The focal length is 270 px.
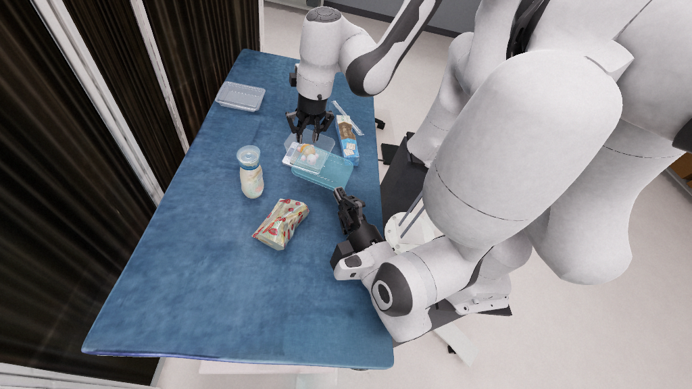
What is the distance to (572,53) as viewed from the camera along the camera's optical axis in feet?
0.616

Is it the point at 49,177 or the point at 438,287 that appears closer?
the point at 438,287

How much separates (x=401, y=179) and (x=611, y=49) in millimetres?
889

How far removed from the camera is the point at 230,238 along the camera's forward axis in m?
0.668

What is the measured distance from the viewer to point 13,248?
437mm

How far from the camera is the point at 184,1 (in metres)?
0.945

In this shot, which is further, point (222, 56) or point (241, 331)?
point (222, 56)

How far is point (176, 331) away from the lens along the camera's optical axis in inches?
20.92

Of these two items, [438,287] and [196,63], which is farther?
[196,63]

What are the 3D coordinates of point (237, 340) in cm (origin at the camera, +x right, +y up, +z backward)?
(-21.8, -29.3, -54.4)

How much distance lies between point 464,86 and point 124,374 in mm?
1265

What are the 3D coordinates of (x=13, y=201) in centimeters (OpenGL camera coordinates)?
(-53.0, -1.1, -43.1)

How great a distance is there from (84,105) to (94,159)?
0.381ft

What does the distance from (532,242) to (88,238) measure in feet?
2.934

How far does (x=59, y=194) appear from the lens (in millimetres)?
514

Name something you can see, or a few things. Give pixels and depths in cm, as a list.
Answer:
- clear plastic tray (238, 95): 95.1 cm
- cracker box (347, 133): 92.9 cm
- bottle (255, 176): 68.3 cm

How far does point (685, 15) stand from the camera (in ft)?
0.514

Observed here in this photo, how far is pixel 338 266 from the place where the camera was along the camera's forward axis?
1.707 feet
